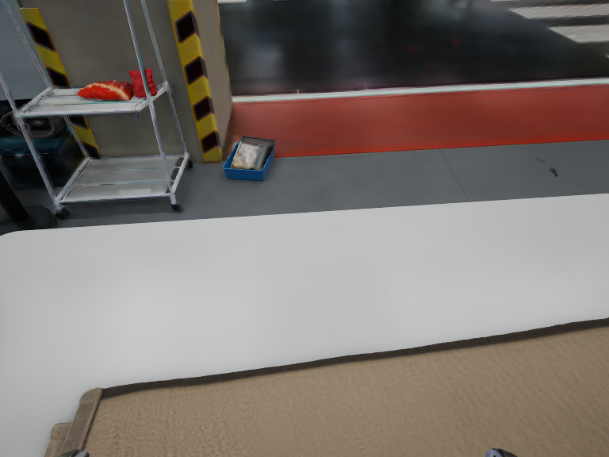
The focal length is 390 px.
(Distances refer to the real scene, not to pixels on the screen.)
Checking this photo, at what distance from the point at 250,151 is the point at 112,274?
66.12 inches

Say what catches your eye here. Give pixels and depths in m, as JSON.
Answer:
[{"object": "blue bin", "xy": [243, 174], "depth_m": 1.965}, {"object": "red wedge", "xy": [112, 90], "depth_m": 1.647}, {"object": "rack", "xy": [155, 173], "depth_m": 1.934}]

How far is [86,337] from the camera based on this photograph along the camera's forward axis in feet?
1.144

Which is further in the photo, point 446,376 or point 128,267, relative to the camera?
point 128,267

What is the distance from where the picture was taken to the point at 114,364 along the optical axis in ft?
1.075

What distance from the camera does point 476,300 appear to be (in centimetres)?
36.7

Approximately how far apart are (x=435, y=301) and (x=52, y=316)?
0.363 m

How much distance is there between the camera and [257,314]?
0.362m

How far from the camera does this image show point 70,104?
1.632 m

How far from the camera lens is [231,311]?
14.40 inches

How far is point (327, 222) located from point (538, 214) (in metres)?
0.250

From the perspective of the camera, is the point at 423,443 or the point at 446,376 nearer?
the point at 423,443

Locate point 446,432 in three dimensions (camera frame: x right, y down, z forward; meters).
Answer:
(0.099, 0.142, 0.270)

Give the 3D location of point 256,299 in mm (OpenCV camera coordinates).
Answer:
(-46, 69, 376)

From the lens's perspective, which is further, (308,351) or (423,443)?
(308,351)

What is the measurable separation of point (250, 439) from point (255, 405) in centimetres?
2.3

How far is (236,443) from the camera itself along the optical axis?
0.267 metres

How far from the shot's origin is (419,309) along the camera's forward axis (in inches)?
14.22
